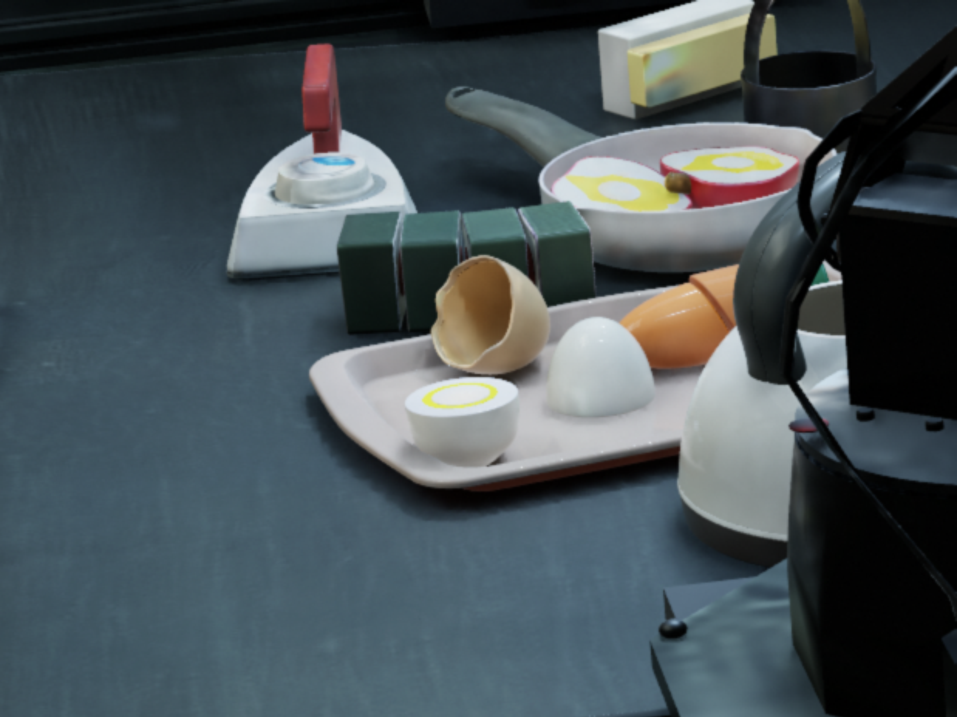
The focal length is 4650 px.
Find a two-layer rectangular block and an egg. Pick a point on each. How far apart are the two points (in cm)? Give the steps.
Two-layer rectangular block: at (668, 79), depth ≈ 197.2 cm
Egg: at (469, 431), depth ≈ 158.7 cm
Offset in the image plane ≈ 17.7 cm
Depth offset = 197.2 − 158.7 = 38.5 cm
Total distance = √(offset in the image plane² + depth offset²) = √(17.7² + 38.5²) = 42.4 cm
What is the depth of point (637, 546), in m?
1.54
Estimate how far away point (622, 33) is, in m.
1.98
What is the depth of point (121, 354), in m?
1.76
